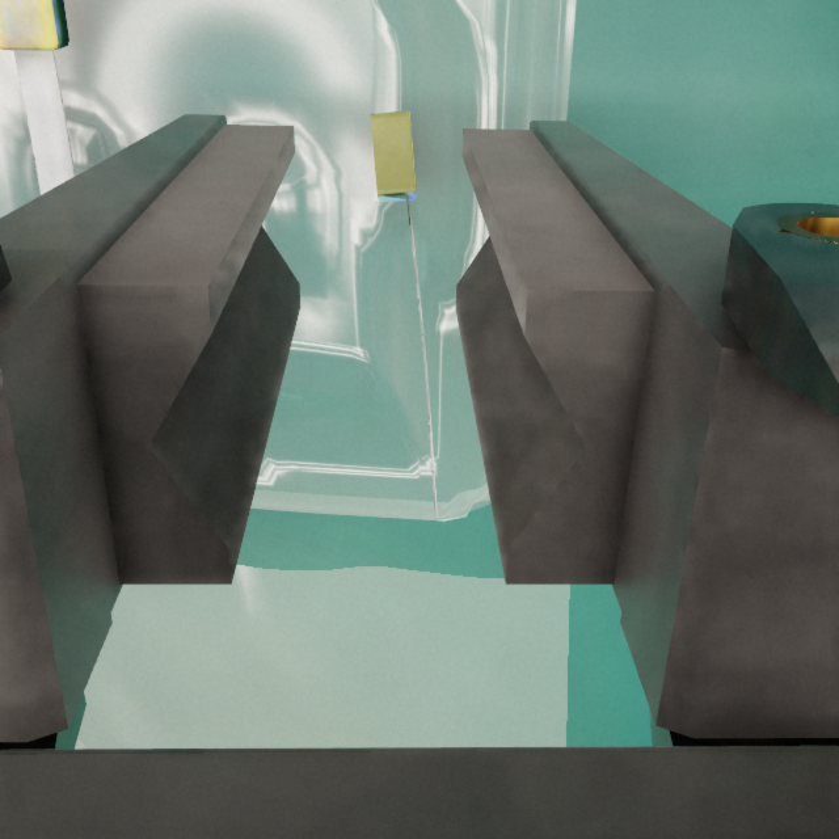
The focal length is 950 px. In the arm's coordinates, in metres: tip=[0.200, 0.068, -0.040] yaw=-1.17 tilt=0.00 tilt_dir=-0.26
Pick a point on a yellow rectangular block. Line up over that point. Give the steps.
Yellow rectangular block: pixel (397, 168)
Spot straight below the gripper: (380, 172)
Gap right in the image ≈ 0.003 m
Gap up in the image ≈ 0.001 m
Image right, in the arm's axes = (cos(yaw), sin(yaw)) = (cos(-1.17), sin(-1.17)) = (0.390, -0.921)
Image up, in the arm's axes = (-sin(yaw), cos(yaw)) = (0.921, 0.390)
Move = gap right · image right + gap up · image up = 0.003 · (0.390, -0.921) + 0.001 · (0.921, 0.390) = (0.002, -0.002) m
Goal = tip + move = (0.200, 0.068) + (0.002, -0.002) = (0.202, 0.066) m
Distance to move = √(0.002² + (-0.002)²) = 0.003 m
Lined up to begin with (within 0.02 m)? 0.003 < 0.02, so yes
